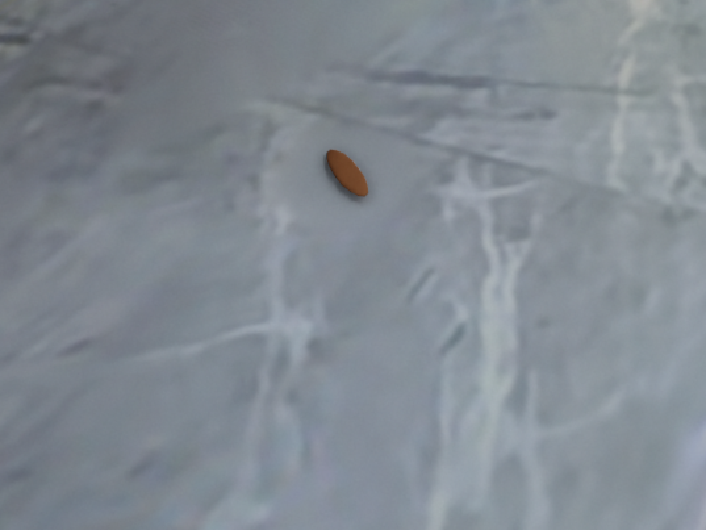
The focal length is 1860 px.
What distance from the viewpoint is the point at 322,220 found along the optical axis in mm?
1196

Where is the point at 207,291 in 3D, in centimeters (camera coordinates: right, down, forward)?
(-9.0, 1.6, 115.3)

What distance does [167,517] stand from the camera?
103.9 centimetres

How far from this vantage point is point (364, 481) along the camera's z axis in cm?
105.8

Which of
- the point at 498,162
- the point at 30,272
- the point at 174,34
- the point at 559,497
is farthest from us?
the point at 174,34

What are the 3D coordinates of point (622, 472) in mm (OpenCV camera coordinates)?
(154, 119, 1065)

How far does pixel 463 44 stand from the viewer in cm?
131.4

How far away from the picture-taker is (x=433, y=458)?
1.070 metres

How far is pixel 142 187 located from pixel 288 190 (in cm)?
9.5

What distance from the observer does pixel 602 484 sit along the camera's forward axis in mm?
1059

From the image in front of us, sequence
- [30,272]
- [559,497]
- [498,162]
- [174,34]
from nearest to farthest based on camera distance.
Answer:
[559,497] → [30,272] → [498,162] → [174,34]

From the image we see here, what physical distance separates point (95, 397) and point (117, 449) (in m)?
0.041

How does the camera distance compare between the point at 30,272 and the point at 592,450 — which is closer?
the point at 592,450

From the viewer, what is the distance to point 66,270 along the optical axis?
45.75 inches

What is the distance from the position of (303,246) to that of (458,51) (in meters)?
0.216

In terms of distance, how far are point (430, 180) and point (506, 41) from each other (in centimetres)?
15.1

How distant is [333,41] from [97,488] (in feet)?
1.338

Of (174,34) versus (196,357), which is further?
(174,34)

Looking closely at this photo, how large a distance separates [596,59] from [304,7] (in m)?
0.213

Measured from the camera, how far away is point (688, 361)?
112.1 centimetres

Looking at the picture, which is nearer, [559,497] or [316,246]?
[559,497]

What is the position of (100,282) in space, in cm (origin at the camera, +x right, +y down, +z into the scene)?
(-15.7, 1.1, 115.6)

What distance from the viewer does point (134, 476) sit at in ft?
3.468
